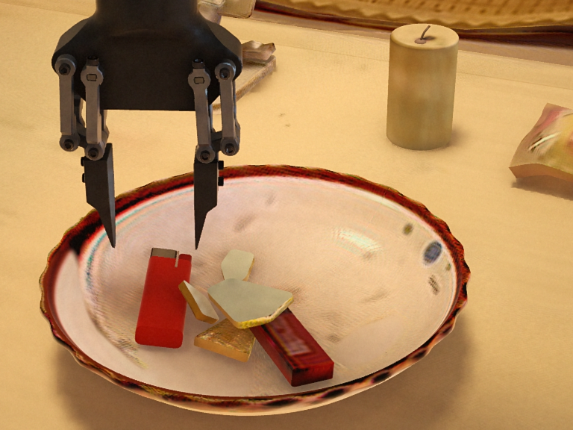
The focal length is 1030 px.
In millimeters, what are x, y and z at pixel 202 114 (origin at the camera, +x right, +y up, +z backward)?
(-42, 50, -511)

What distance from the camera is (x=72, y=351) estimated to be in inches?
19.67

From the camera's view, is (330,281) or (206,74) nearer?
(206,74)

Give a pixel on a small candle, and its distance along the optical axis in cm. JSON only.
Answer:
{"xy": [412, 110], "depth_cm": 75.9}

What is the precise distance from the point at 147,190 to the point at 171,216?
0.022 meters

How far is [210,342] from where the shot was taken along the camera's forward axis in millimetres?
542

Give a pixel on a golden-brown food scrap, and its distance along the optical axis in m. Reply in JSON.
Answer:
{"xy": [242, 345], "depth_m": 0.539}

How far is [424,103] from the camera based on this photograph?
75.4 centimetres

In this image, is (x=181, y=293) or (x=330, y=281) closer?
(x=181, y=293)

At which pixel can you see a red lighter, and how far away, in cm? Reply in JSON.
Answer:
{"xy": [157, 325], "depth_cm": 54.0}

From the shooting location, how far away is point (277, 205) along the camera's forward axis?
2.151ft

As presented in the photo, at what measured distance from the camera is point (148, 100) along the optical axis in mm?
514

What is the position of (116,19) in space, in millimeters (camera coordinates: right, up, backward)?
(-79, 91, -482)

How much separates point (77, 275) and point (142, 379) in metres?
0.089

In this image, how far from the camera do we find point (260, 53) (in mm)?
884

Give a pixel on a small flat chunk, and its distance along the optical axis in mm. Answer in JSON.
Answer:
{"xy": [232, 261], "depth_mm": 609}

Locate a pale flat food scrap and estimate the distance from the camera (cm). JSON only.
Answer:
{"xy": [240, 298], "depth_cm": 55.3}

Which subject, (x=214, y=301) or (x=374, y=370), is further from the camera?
(x=214, y=301)

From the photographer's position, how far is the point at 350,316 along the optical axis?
0.573 metres

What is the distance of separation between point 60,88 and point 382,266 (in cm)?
21.7

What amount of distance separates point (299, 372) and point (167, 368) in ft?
0.239

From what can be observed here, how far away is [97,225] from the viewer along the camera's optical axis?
1.995 ft
